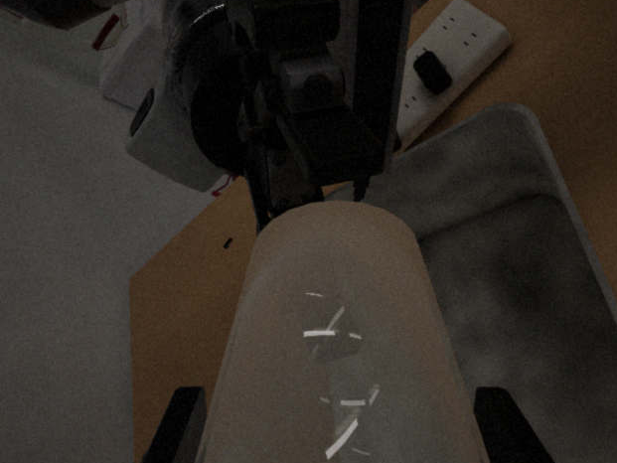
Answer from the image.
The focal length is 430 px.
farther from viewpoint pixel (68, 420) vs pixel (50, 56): Pixel (50, 56)
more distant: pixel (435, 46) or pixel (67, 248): Pixel (67, 248)
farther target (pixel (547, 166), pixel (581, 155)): Pixel (581, 155)
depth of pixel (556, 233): 40.9 cm
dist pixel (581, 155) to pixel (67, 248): 97.6 cm
